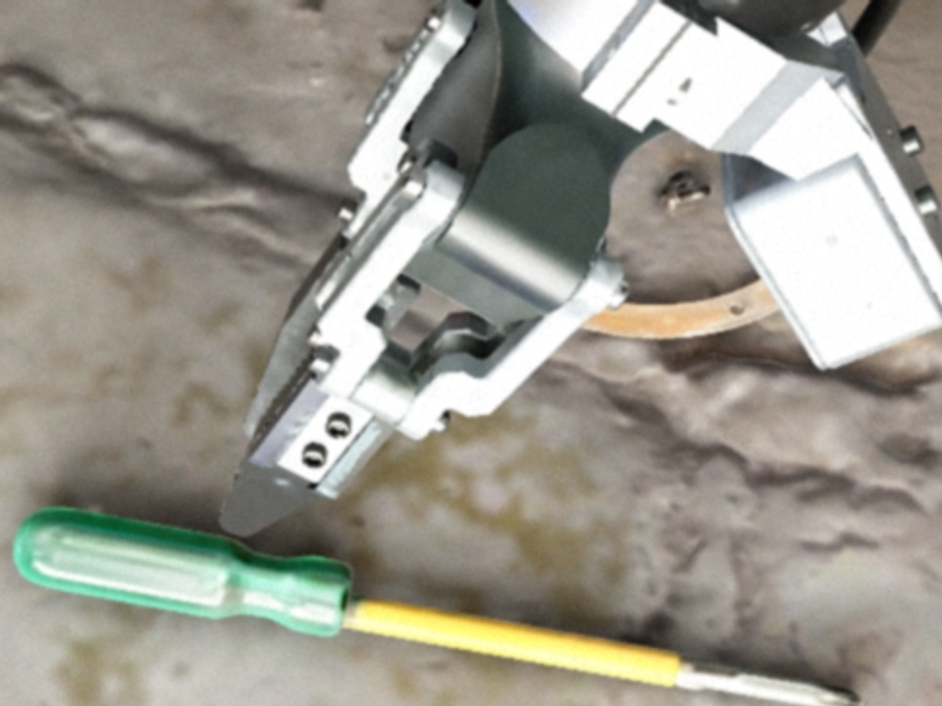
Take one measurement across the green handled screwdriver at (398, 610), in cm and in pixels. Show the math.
Real size ≈ 21.3 cm
Edge pixels: (15, 540), (856, 694)
Size in the image = √((856 - 15)² + (694 - 540)²) = 855 px
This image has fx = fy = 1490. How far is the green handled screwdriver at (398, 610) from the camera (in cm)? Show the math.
Depth = focal length × real size / size in the image = 1490 × 21.3 / 855 = 37.1 cm
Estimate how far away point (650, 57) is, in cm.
22.5
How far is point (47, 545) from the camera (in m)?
0.367
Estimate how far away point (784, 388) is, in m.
0.407
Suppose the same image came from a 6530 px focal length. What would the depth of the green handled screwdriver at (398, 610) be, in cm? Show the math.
Depth = focal length × real size / size in the image = 6530 × 21.3 / 855 = 162.7 cm
